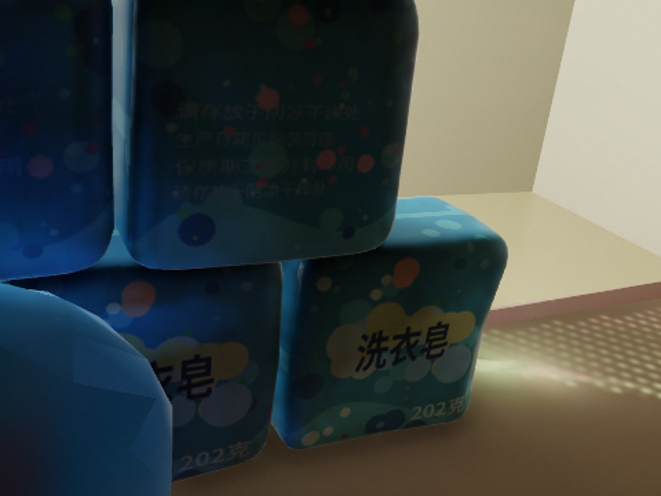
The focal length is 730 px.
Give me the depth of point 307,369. 9.4 inches.
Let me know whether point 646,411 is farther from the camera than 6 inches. Yes.
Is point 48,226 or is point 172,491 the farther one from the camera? Point 172,491.
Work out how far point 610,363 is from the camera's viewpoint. 13.5 inches.
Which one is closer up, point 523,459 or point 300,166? Point 300,166.
